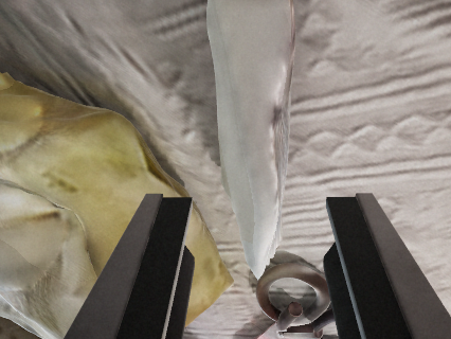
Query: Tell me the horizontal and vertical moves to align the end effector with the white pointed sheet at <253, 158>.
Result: 1 millimetre left; 9 millimetres up
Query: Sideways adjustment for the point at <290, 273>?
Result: 15 millimetres right
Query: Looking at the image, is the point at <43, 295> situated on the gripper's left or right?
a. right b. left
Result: b
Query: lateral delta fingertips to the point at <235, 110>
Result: 7 millimetres left
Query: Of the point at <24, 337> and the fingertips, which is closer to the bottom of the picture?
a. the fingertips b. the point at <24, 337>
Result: b
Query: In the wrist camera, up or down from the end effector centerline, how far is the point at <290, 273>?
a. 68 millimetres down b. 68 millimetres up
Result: a
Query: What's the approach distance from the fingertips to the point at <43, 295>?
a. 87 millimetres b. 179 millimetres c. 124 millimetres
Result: a
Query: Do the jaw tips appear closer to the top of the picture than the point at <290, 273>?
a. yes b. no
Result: a
